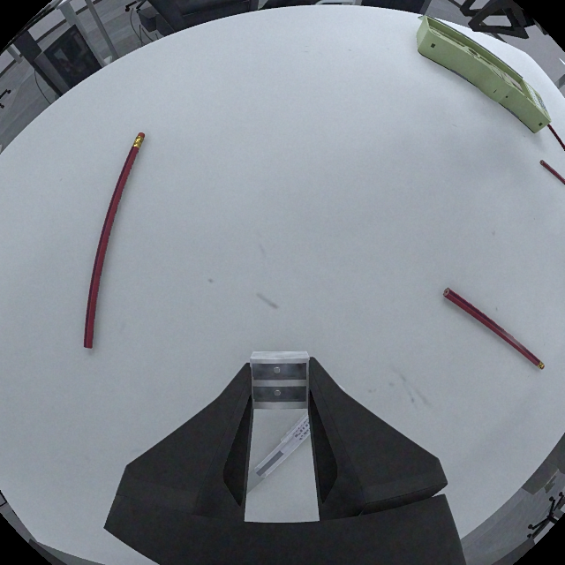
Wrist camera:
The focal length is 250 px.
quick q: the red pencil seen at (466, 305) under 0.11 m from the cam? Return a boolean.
false

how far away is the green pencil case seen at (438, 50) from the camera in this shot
~0.191 m

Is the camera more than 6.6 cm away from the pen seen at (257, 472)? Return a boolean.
true

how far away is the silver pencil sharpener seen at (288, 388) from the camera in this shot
~0.101 m

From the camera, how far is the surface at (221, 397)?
~0.075 m

